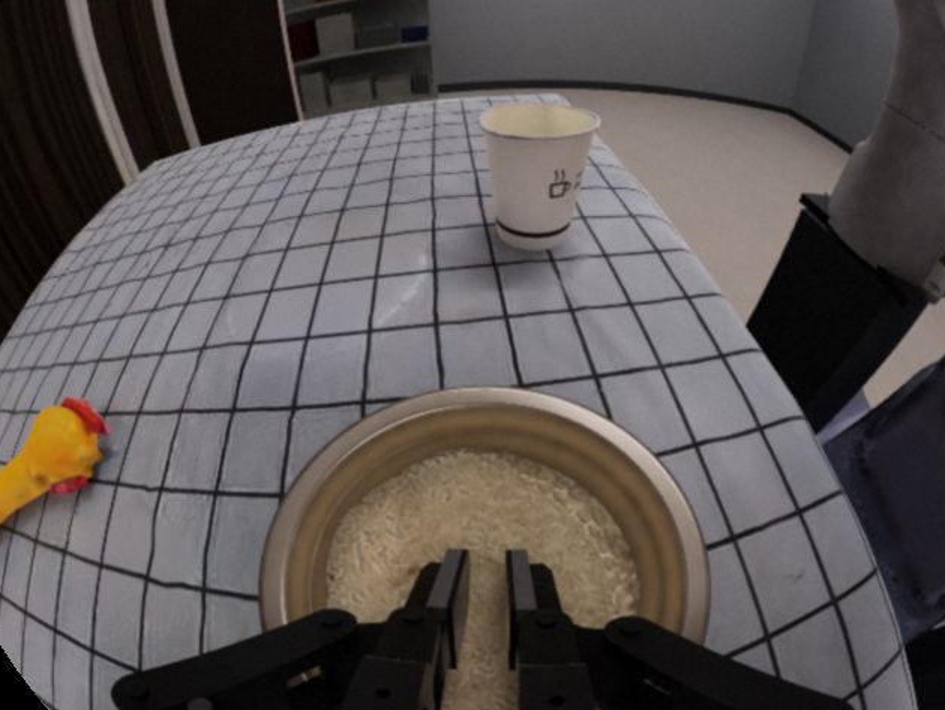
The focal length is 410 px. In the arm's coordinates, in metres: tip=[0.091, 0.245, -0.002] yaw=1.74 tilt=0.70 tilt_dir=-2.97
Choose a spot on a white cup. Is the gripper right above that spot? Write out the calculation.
White cup: pixel (536, 213)
Going straight down, the gripper lands at: (487, 586)
Offset right in the image: about 0.025 m
Offset up in the image: about 0.204 m
Image right, in the arm's axes = (cos(yaw), sin(yaw)) = (cos(1.74), sin(1.74)) = (-0.168, 0.986)
Image up, in the arm's axes = (-sin(yaw), cos(yaw)) = (-0.986, -0.168)
Move = offset right * image right + offset up * image up = 0.025 * (-0.168, 0.986) + 0.204 * (-0.986, -0.168) = (-0.205, -0.010) m
Target = tip + move = (0.091, 0.245) + (-0.205, -0.010) = (-0.114, 0.235) m
Length of the move = sqrt((-0.205)^2 + (-0.010)^2) = 0.205 m
Lined up (within 0.02 m)? 0.205 >= 0.02, so no
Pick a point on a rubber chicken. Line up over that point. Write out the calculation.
Rubber chicken: pixel (72, 425)
Going straight down, the gripper lands at: (487, 586)
Offset right in the image: about -0.225 m
Offset up in the image: about 0.030 m
Image right, in the arm's axes = (cos(yaw), sin(yaw)) = (cos(1.74), sin(1.74)) = (-0.168, 0.986)
Image up, in the arm's axes = (-sin(yaw), cos(yaw)) = (-0.986, -0.168)
Move = offset right * image right + offset up * image up = -0.225 * (-0.168, 0.986) + 0.030 * (-0.986, -0.168) = (0.008, -0.227) m
Target = tip + move = (0.091, 0.245) + (0.008, -0.227) = (0.099, 0.018) m
Length of the move = sqrt(0.008^2 + (-0.227)^2) = 0.227 m
Lined up before moving (within 0.02 m)? 0.227 >= 0.02, so no
